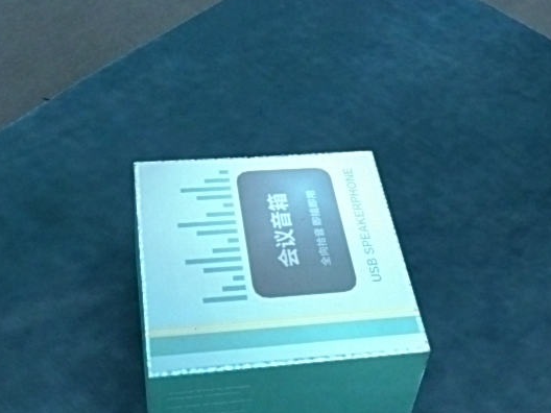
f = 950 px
(1) How much more depth does pixel (308, 175) have than the teal box at (276, 341), in mm?
Solution: 84 millimeters
(2) How far away does pixel (319, 276) sit from the point where this was shot, in mm?
Solution: 562 millimeters
(3) how far away is pixel (174, 328) from the camera in this shot
Use mm.
Solution: 532 millimeters
(4) I want to know how far the teal box at (276, 341) is from pixel (396, 318). Use mm.
Solution: 71 millimeters
